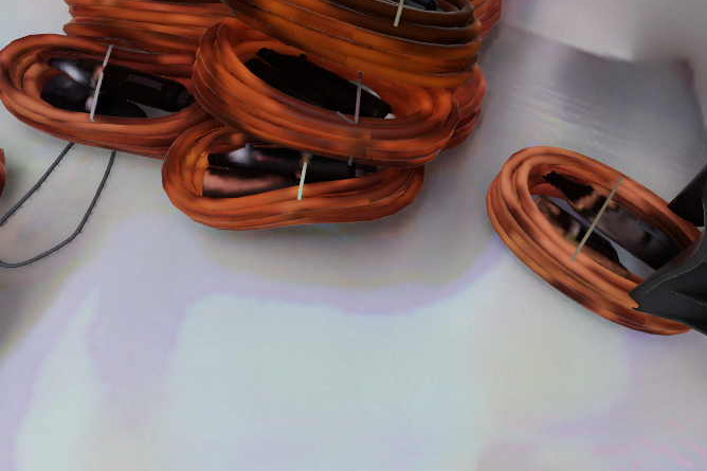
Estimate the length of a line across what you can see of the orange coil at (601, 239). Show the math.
Physical size: about 8.6 cm
Opposite edges: (567, 296), (636, 181)
Size in the image = sqrt((636 - 567)^2 + (296 - 181)^2) = 134 px
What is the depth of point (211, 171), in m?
0.29
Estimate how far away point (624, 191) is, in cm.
31.8
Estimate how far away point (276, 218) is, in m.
0.29
